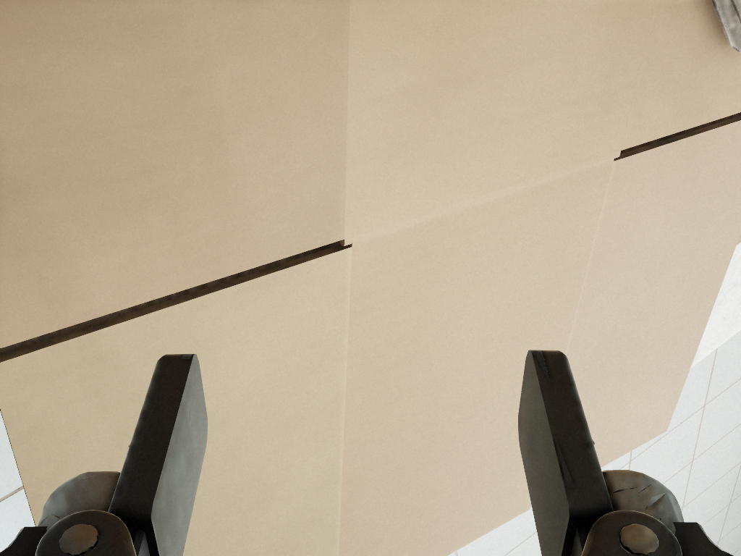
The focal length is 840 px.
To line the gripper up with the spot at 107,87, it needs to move 62 millimeters left.
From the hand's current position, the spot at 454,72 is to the right.
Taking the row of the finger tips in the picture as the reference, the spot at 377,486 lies below it.
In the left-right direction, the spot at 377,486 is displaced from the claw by 5 millimeters right.
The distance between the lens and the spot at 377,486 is 365 millimeters.
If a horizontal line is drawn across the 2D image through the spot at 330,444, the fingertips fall above it.
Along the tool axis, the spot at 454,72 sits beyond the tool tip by 131 millimeters.
